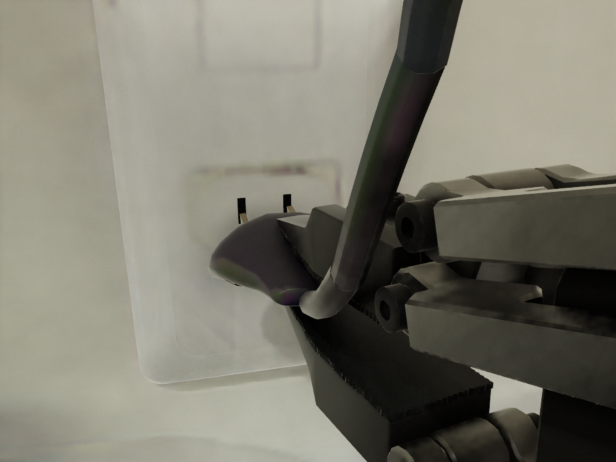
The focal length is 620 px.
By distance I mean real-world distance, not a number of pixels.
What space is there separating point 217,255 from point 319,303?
50mm

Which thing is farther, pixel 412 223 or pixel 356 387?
pixel 356 387

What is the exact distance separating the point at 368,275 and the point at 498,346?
3.8 cm

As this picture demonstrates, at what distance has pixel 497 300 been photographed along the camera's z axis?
0.209 feet

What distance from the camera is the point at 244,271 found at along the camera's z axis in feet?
0.42

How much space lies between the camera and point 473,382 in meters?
0.10

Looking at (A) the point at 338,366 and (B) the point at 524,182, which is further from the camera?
(A) the point at 338,366

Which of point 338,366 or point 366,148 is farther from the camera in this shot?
point 338,366

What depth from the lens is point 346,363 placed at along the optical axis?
0.11 m

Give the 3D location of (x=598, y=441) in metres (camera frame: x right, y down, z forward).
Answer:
(0.027, 0.019, 0.057)

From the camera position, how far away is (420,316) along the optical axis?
0.07 m

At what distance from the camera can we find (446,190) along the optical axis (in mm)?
73

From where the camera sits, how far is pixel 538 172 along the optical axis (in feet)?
0.26

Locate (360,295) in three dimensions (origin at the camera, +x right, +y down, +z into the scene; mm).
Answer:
(8, 10, 98)

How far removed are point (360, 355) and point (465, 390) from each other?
0.067ft

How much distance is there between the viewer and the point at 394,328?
0.08m

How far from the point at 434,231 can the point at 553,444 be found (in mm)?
25
